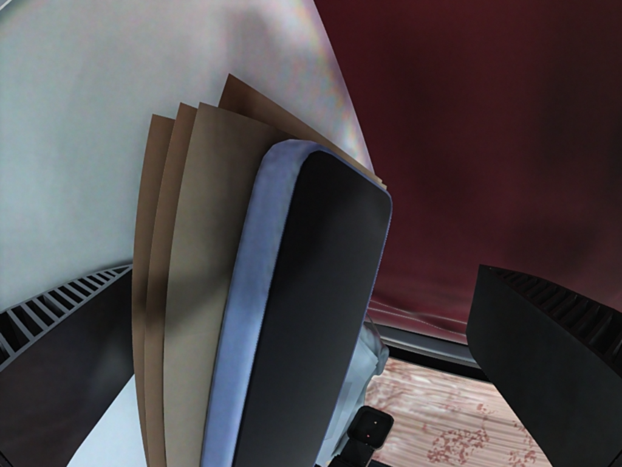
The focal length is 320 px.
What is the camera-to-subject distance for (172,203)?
2.56 inches

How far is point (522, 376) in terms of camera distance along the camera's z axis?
0.056 meters

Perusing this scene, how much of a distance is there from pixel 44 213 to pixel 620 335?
0.137 metres

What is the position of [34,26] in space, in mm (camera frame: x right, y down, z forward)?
(-67, -50, 43)

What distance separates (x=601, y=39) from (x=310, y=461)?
1.380 feet

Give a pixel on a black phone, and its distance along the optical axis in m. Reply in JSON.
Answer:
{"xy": [259, 371], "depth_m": 0.075}

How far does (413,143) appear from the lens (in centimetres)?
45.1

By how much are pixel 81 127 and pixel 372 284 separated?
12.3 centimetres

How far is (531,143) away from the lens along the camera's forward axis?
33.1cm

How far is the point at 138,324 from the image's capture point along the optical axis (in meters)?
0.069

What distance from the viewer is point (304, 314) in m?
0.088

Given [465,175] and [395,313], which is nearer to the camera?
[465,175]

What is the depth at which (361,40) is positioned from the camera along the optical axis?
34.1 cm

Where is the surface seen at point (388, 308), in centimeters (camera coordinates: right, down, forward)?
(28.2, 27.3, 110.0)

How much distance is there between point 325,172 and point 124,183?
5.9cm

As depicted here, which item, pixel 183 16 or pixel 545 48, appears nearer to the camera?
pixel 183 16

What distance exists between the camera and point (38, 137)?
5.6cm
